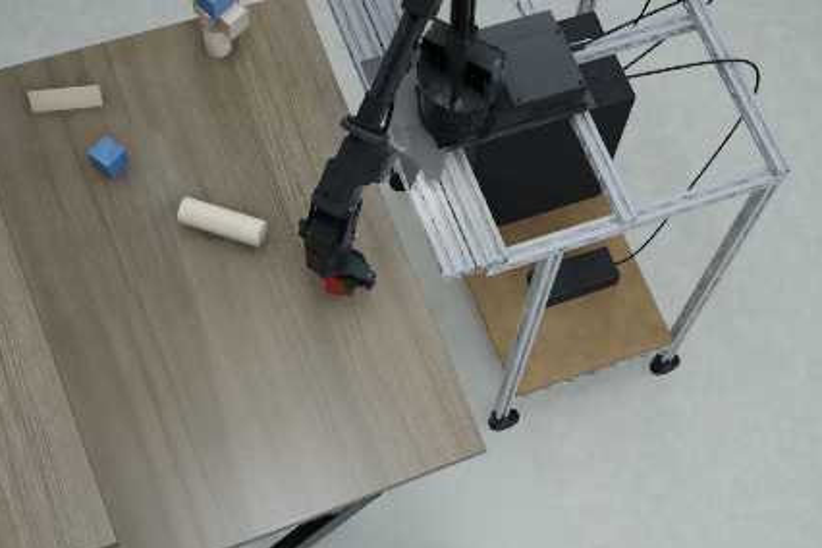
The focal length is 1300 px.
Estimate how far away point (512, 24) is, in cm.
161.5
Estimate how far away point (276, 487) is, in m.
1.375
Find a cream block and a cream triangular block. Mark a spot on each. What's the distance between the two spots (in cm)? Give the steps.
Cream block: pixel (234, 20), depth ≈ 148.9 cm
Cream triangular block: pixel (72, 97), depth ≈ 150.5 cm
Offset in the image plane ≈ 20.9 cm
Depth offset = 150.5 - 148.9 = 1.6 cm
Distance = sqrt(offset in the image plane^2 + depth offset^2) = sqrt(20.9^2 + 1.6^2) = 21.0 cm
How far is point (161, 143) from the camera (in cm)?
150.9
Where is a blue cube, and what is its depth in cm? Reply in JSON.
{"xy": [109, 149], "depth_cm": 146.6}
